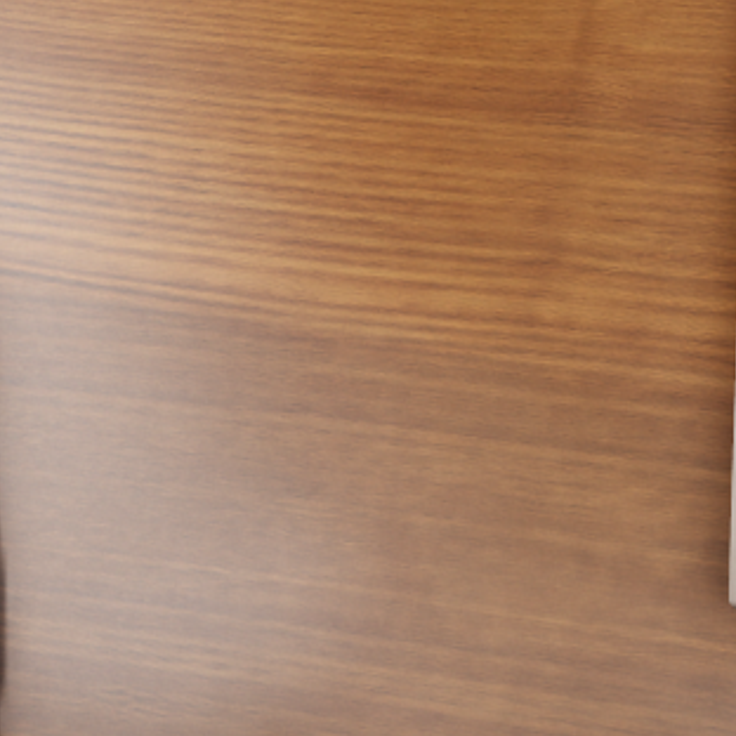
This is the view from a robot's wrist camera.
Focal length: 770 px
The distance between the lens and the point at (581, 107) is 6.6 inches.
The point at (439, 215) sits 6.3 inches from the camera.
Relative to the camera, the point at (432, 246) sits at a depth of 6.3 inches.
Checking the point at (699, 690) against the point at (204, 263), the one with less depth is the point at (699, 690).
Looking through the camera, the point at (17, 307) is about 6.2 inches away.
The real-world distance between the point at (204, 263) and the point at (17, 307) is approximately 1.5 inches.
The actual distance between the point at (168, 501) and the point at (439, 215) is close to 3.1 inches.
